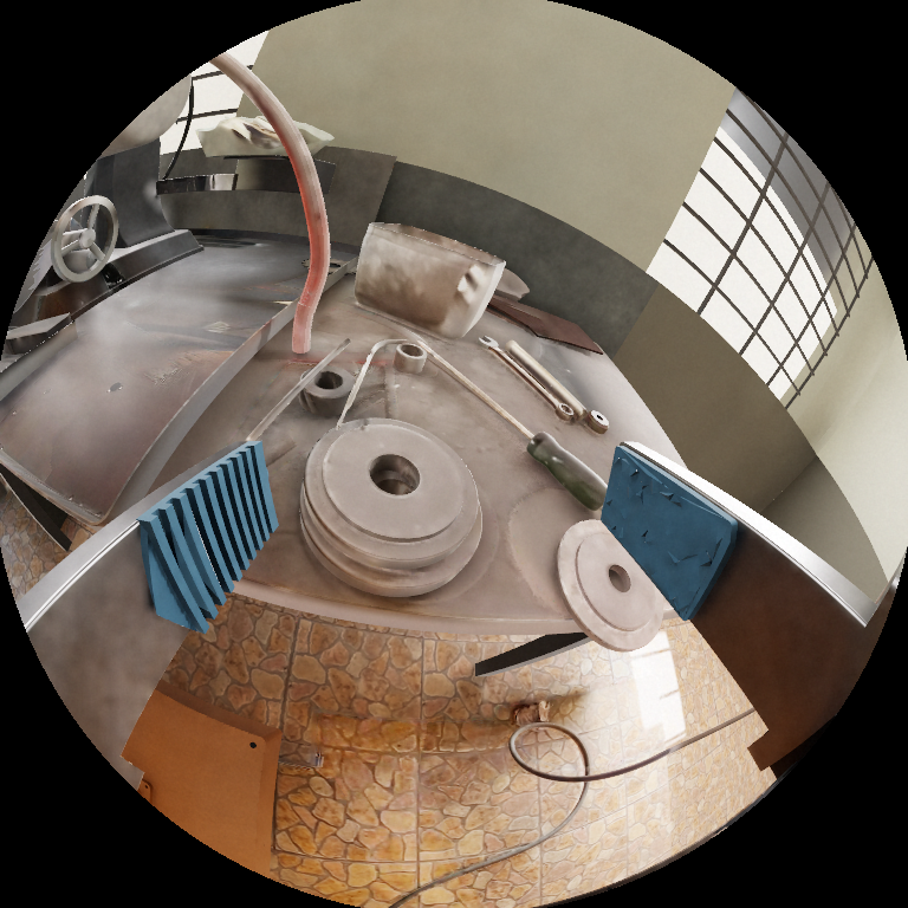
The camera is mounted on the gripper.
- What is the remaining forward travel for the fingers to reach the square bin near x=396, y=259? Round it.
- 0.31 m
- State the lateral offset of the grey flange near x=401, y=449 with respect to the gripper tips. Round it.
- left: 0.02 m
- How far forward until the jaws are level with the pinkish hose near x=296, y=153? Round it.
- 0.15 m
- Left or right of the claw is the pinkish hose near x=296, y=153?
- left
- In the tool frame, what's the up/down move from the current aim to the pinkish hose near x=296, y=153? Round it.
- up: 0.20 m
- Forward gap along the gripper's axis between gripper tips and the surface at x=382, y=495? Round it.
- 0.07 m
- Where's the square bin relative to the claw, left or right?
- left
- The thin rod near x=274, y=414 — depth? Round it.
- 0.17 m
